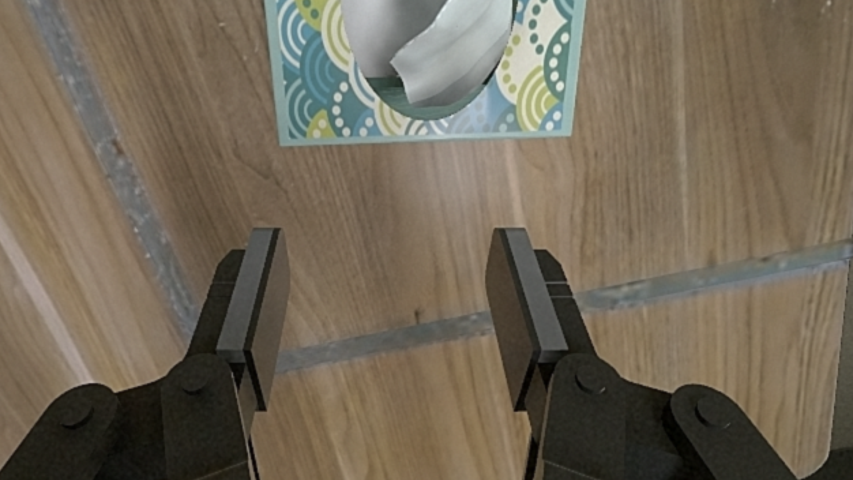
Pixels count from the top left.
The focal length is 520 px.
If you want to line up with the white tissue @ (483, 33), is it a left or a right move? right
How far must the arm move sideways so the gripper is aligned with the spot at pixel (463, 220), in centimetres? right: 5.5 cm
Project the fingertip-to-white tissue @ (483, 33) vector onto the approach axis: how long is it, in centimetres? ~7.2 cm
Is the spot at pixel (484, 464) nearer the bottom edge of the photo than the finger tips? yes
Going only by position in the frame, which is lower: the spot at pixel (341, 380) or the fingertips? the spot at pixel (341, 380)
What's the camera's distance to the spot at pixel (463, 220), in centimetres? ~34.7 cm
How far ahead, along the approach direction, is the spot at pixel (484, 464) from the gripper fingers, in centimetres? ~10.5 cm
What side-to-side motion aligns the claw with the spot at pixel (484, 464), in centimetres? right: 8.6 cm
